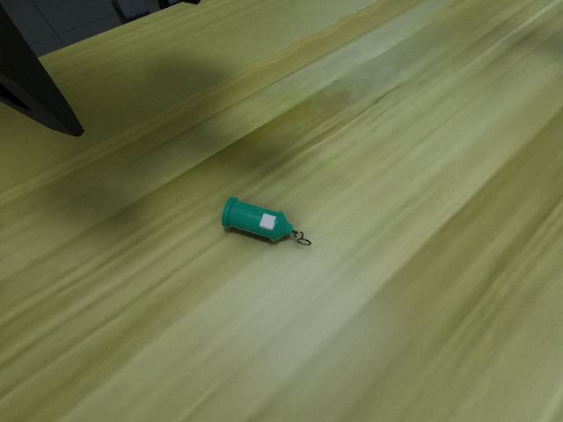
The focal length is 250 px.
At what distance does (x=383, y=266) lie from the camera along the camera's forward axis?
14.6 cm

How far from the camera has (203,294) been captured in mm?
138

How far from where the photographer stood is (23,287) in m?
0.14

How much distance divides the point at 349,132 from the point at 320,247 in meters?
0.10

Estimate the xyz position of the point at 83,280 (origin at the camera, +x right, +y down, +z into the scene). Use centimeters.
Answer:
(-11.2, 3.9, 14.1)

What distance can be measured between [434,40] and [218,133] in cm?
22.6

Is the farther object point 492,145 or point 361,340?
point 492,145

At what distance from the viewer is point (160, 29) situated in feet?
0.80

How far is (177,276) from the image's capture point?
0.14 meters

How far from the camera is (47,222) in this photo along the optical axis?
0.16 m

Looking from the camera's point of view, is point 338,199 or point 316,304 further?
point 338,199

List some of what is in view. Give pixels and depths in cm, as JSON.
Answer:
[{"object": "green charm", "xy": [243, 221], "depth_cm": 13.9}]

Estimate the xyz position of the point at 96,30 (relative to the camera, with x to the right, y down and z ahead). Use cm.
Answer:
(-109.1, -106.5, 147.2)

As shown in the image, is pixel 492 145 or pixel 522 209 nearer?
pixel 522 209

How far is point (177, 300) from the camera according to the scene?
0.14 meters

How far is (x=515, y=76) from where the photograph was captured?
21.8 centimetres

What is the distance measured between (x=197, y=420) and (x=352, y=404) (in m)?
0.07

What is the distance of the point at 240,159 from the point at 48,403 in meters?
0.16
